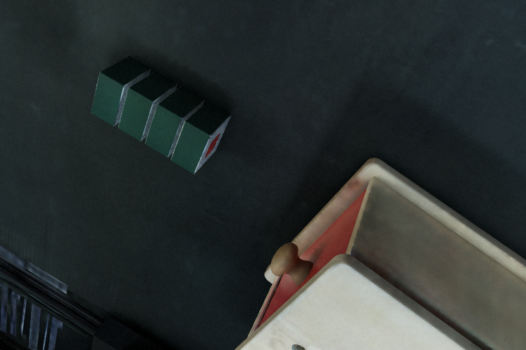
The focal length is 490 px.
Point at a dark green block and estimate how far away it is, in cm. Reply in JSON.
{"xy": [208, 129], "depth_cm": 33.6}
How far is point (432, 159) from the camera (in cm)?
31.3
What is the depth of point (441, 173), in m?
0.315
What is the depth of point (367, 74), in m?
0.306
